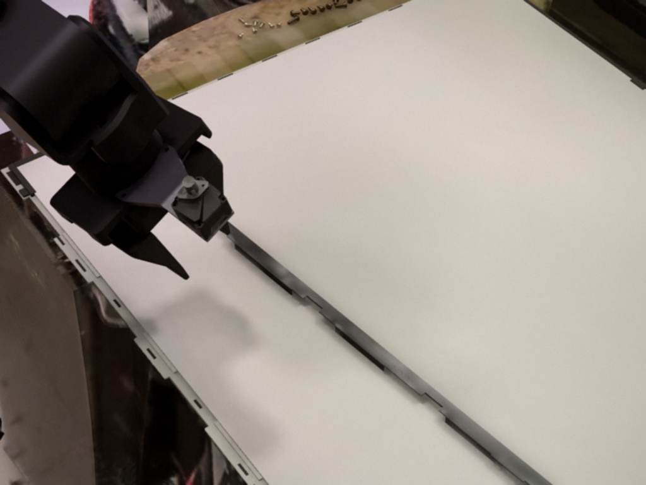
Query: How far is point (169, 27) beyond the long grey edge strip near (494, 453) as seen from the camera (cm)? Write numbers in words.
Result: eighty-six centimetres
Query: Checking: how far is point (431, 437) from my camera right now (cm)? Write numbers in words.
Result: ninety-two centimetres
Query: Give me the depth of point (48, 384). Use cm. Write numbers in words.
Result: one hundred sixty-nine centimetres
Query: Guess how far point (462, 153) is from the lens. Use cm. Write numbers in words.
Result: one hundred twelve centimetres
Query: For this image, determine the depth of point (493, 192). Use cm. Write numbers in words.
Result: one hundred nine centimetres
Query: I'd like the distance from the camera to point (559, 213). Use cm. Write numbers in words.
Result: one hundred eight centimetres
